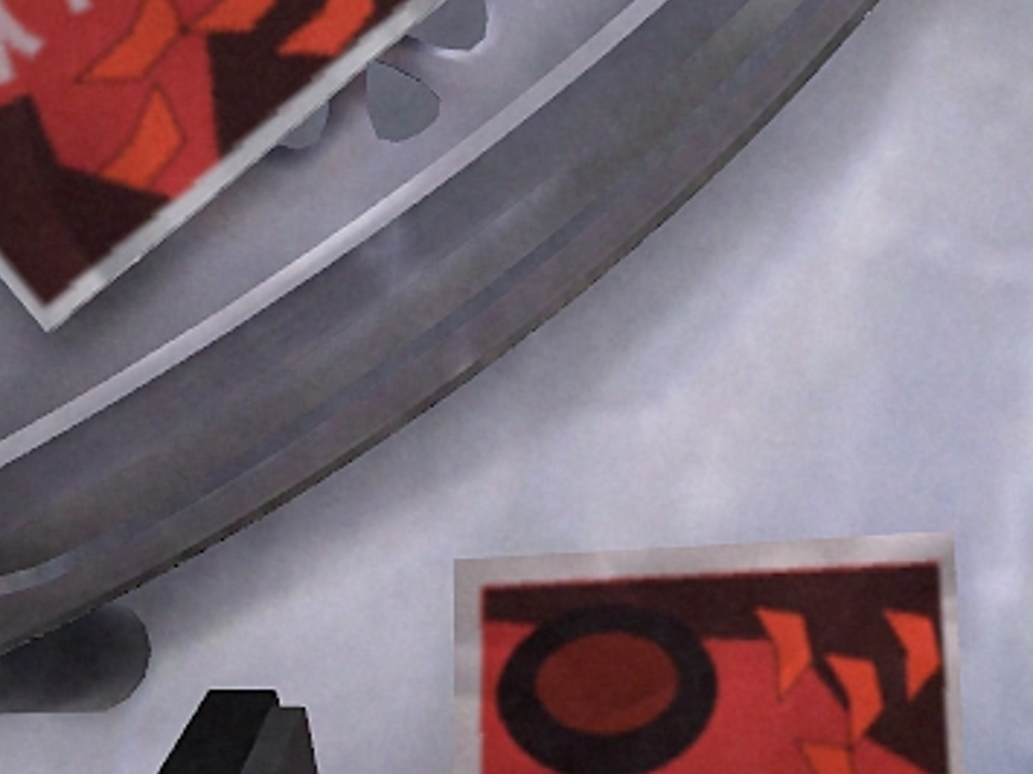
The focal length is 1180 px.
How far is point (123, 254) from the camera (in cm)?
11.0
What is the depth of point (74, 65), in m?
0.11
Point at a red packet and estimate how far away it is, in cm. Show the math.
Position in the image: (653, 682)
Edge pixels: (454, 757), (962, 753)
Size in the image = √((962 − 454)² + (757 − 753)²) = 508 px
Actual size ≈ 5.9 cm
Depth = focal length × actual size ÷ size in the image = 1180 × 5.9 ÷ 508 = 13.7 cm
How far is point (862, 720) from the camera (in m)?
0.14
